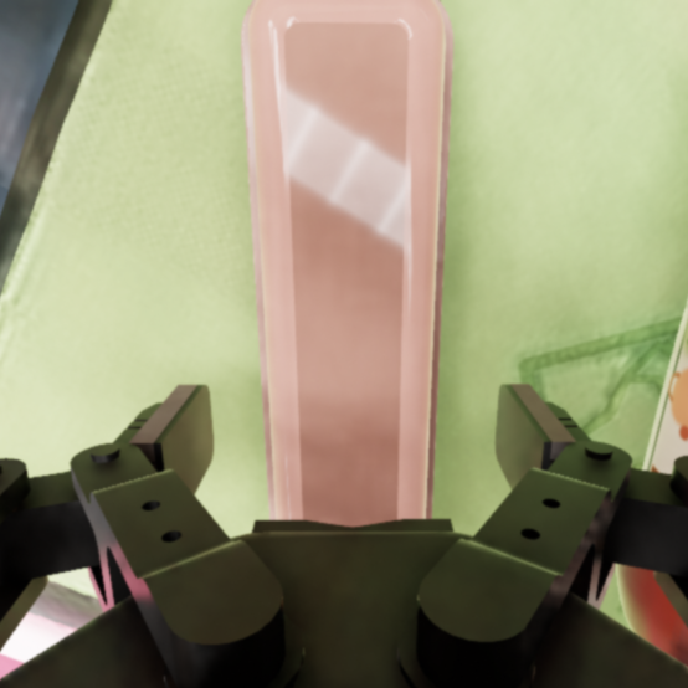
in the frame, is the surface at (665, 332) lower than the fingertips No.
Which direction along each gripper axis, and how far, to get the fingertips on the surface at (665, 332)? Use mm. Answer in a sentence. 92 millimeters to the right, 17 millimeters up and 19 millimeters forward to get there.
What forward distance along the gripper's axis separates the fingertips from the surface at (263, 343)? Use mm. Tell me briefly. About 11 millimeters.
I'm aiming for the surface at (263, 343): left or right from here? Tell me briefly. That's left.
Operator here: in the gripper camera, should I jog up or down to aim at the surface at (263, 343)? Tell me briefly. Move up in the image.
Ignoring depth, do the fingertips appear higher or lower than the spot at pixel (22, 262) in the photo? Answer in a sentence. The fingertips are lower in the photo.
